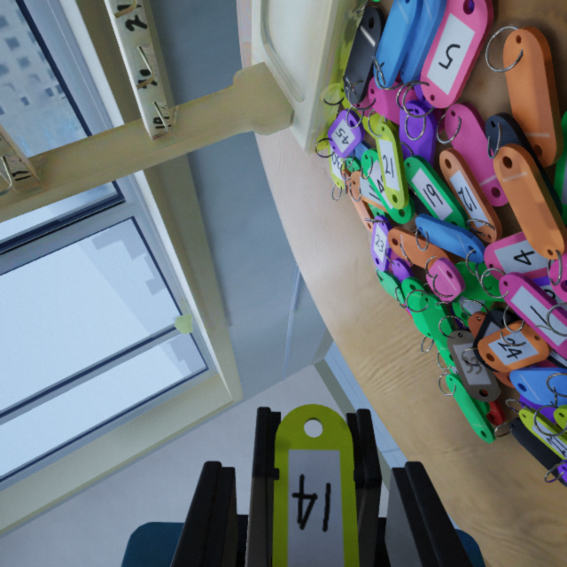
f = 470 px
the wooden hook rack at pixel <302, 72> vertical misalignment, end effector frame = Up 4 in
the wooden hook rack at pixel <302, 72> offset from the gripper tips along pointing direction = 9 in
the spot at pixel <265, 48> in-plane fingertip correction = Left 1 in / up 5 in
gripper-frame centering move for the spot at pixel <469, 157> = Right 3 in / up 3 in
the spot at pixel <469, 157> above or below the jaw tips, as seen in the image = Above
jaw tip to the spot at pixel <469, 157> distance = 7 in
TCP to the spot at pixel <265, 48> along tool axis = 11 in
